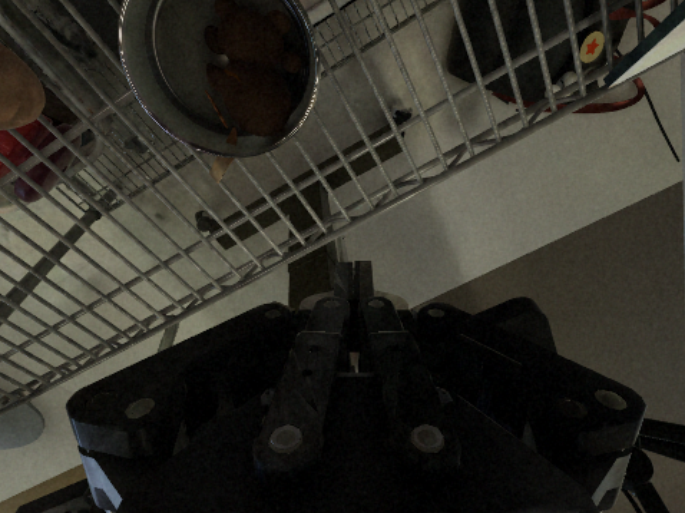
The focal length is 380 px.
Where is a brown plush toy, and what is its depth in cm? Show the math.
Location: (240, 37)
Edges: (236, 124), (260, 12)
Size in pixels = sqrt((260 - 236)**2 + (124 - 12)**2) = 115 px
True size ~ 5.7 cm
Depth = focal length * true size / size in pixels = 380 * 5.7 / 115 = 18.8 cm
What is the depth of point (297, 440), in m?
0.07
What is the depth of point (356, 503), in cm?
6.3
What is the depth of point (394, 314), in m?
0.12
